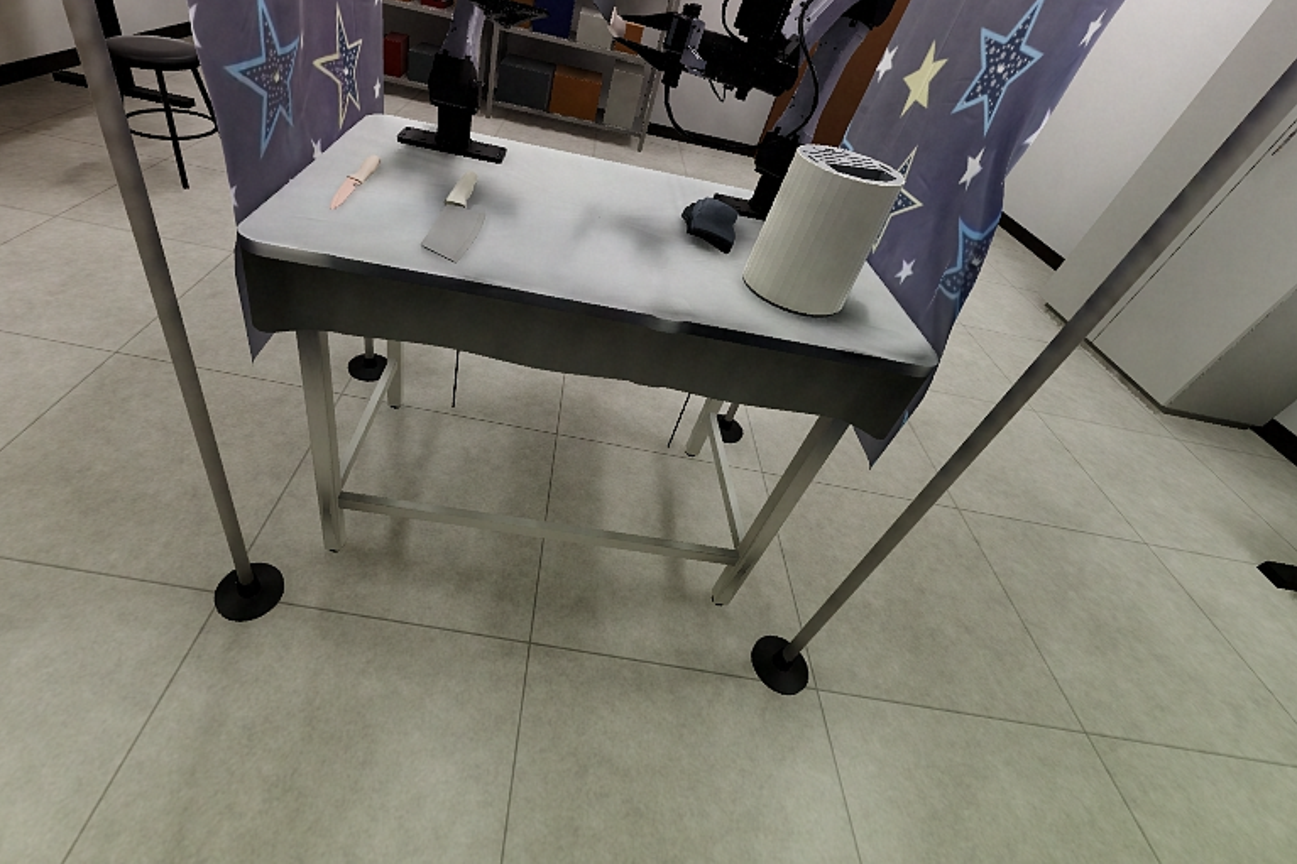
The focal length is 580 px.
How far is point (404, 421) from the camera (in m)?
1.554
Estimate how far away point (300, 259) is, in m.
0.743
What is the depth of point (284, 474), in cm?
135.4
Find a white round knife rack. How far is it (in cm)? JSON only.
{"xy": [809, 261], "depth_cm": 79.9}
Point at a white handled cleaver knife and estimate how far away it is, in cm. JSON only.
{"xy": [445, 240], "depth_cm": 81.3}
